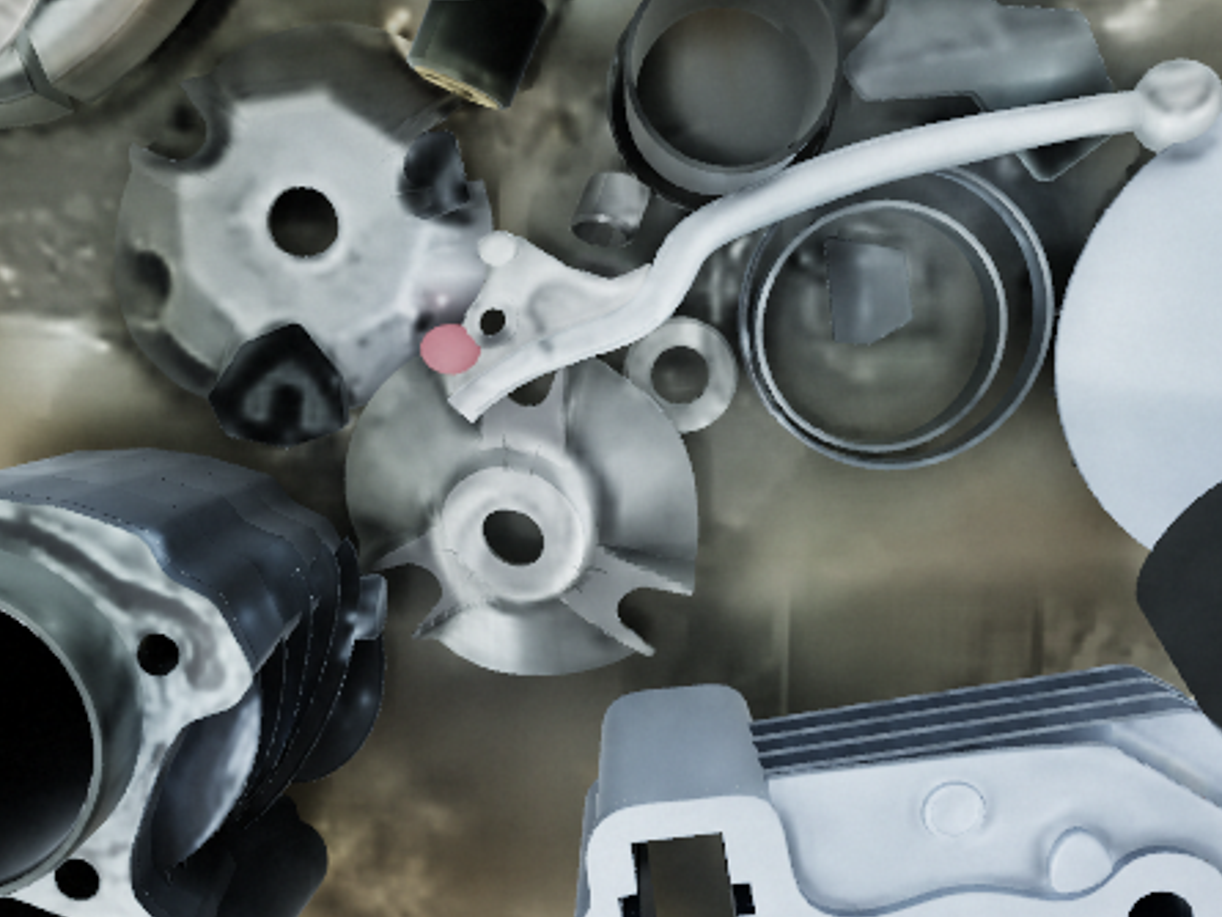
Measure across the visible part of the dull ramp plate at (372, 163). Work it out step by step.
Real span ~ 9.4 cm
Edge pixels: (148, 356), (450, 90)
Apparent span = sqrt((450 - 148)**2 + (356 - 90)**2) = 402 px
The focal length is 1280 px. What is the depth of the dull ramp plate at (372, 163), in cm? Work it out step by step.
Depth = focal length * real span / apparent span = 1280 * 9.4 / 402 = 29.9 cm
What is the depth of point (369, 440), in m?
0.300
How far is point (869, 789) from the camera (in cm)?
21.8
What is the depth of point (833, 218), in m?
0.279
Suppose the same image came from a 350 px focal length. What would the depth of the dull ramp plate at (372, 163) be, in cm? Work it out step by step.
Depth = focal length * real span / apparent span = 350 * 9.4 / 402 = 8.2 cm
